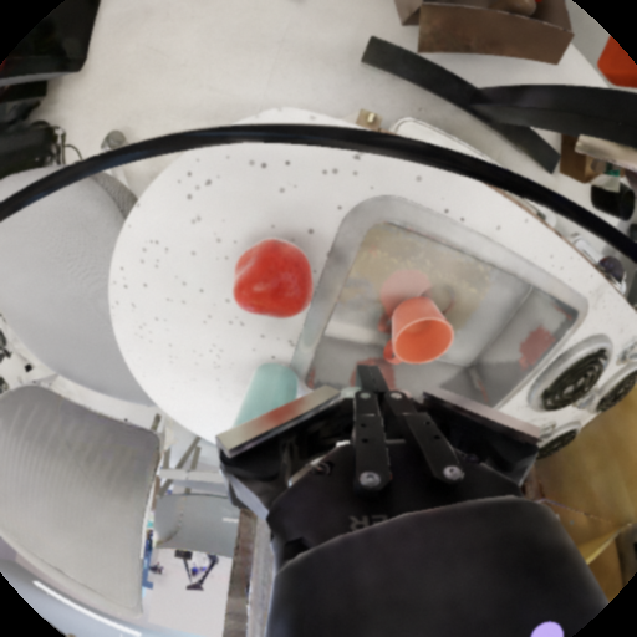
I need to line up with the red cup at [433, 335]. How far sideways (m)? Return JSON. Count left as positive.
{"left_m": -0.083}
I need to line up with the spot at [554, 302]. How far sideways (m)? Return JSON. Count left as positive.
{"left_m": -0.203}
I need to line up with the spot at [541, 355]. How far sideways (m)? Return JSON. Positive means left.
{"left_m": -0.194}
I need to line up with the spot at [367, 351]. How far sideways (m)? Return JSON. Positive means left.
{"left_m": -0.018}
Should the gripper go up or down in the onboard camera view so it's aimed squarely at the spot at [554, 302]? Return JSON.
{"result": "up"}
